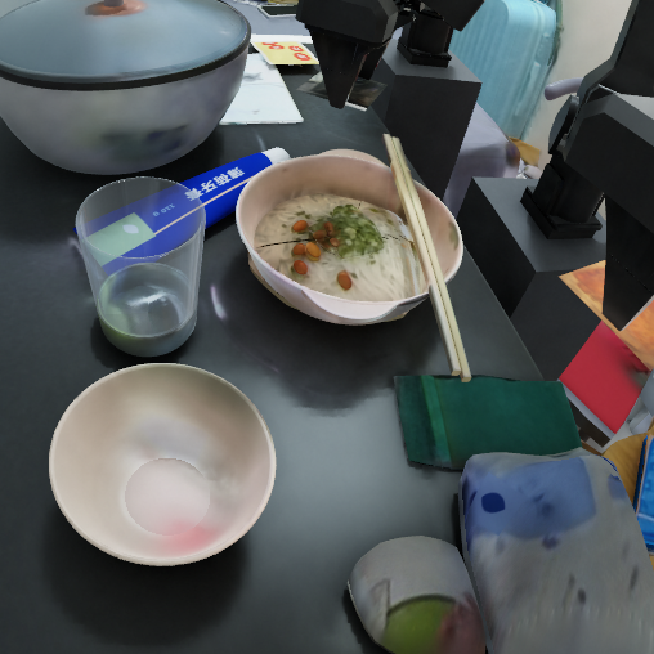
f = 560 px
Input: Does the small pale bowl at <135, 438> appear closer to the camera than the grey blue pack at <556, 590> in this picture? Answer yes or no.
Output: No.
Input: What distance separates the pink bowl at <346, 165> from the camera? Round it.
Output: Approximately 0.43 meters.
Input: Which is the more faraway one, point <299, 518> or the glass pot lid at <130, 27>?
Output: The glass pot lid at <130, 27>.
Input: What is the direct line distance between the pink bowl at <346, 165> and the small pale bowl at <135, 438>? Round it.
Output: Approximately 0.26 meters.
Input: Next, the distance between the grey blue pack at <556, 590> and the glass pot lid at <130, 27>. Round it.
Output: Approximately 0.47 meters.
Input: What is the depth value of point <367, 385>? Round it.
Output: Approximately 0.36 meters.
